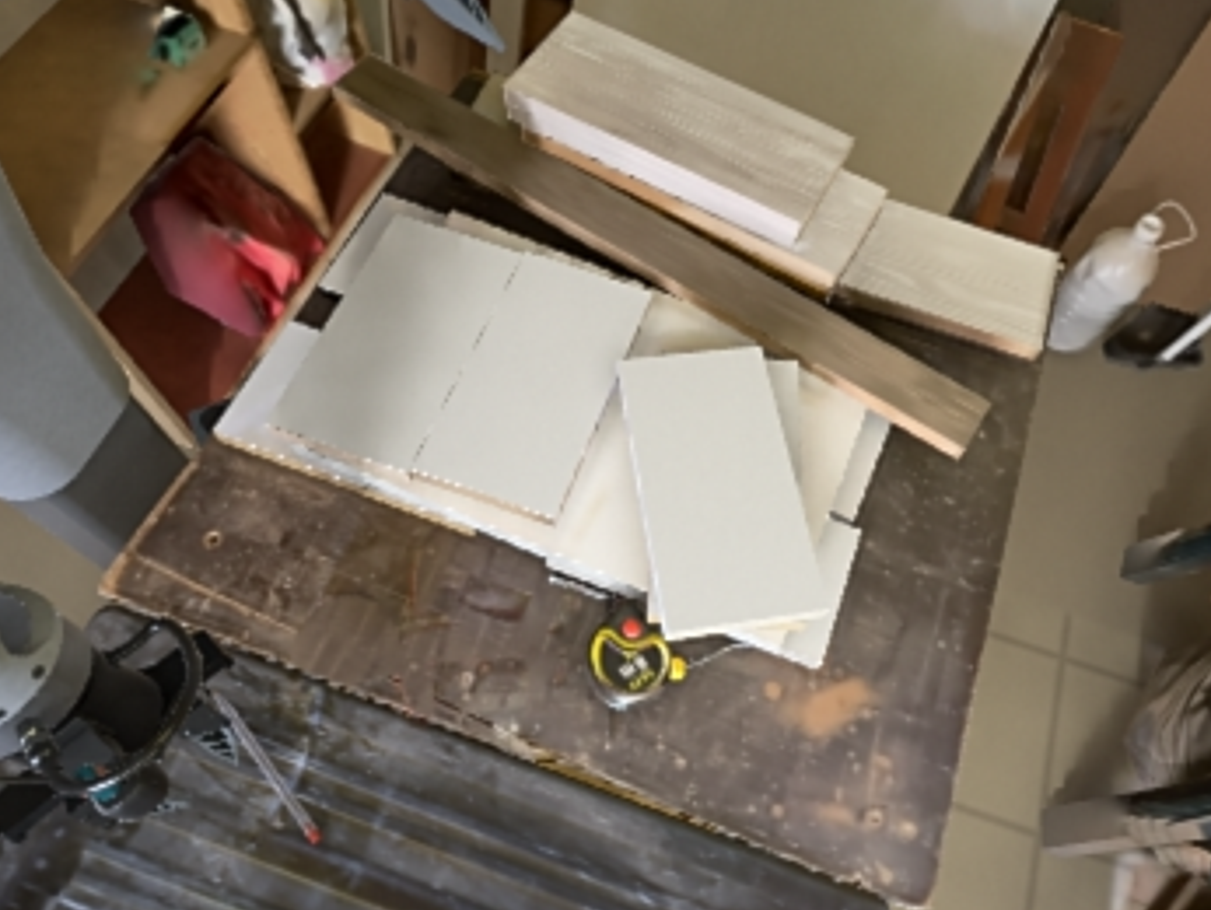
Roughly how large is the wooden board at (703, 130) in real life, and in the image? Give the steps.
Real span ≈ 30.9 cm
Edge pixels: (535, 52), (828, 188)
Apparent span = √((828 − 535)² + (188 − 52)²) = 323 px
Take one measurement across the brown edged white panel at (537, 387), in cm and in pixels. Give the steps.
Real span ≈ 12.7 cm
Edge pixels: (469, 358), (603, 416)
Apparent span = √((603 − 469)² + (416 − 358)²) = 146 px
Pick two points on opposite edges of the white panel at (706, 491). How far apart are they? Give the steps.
Real span ≈ 12.7 cm
Edge pixels: (640, 503), (793, 476)
Apparent span = √((793 − 640)² + (503 − 476)²) = 155 px
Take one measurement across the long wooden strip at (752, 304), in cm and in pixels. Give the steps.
Real span ≈ 70.7 cm
Edge pixels: (343, 73), (976, 431)
Apparent span = √((976 − 343)² + (431 − 73)²) = 727 px
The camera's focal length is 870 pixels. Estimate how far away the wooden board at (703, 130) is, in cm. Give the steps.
Distance = focal length × real span ÷ apparent span = 870 × 30.9 ÷ 323 = 83.2 cm
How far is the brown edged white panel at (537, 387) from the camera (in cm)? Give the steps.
Distance = focal length × real span ÷ apparent span = 870 × 12.7 ÷ 146 = 75.7 cm
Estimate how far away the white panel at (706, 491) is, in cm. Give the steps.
Distance = focal length × real span ÷ apparent span = 870 × 12.7 ÷ 155 = 71.3 cm
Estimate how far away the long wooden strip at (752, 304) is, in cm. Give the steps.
Distance = focal length × real span ÷ apparent span = 870 × 70.7 ÷ 727 = 84.6 cm
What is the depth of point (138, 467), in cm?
82.8
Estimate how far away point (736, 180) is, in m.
0.787
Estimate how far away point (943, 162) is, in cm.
159.6
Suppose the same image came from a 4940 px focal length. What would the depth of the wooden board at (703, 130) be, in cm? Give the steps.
Distance = focal length × real span ÷ apparent span = 4940 × 30.9 ÷ 323 = 472.6 cm
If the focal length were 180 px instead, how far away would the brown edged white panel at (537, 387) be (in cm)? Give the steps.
Distance = focal length × real span ÷ apparent span = 180 × 12.7 ÷ 146 = 15.7 cm
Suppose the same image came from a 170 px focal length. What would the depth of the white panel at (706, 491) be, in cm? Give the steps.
Distance = focal length × real span ÷ apparent span = 170 × 12.7 ÷ 155 = 13.9 cm
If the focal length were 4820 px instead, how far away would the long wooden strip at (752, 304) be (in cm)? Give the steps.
Distance = focal length × real span ÷ apparent span = 4820 × 70.7 ÷ 727 = 468.7 cm
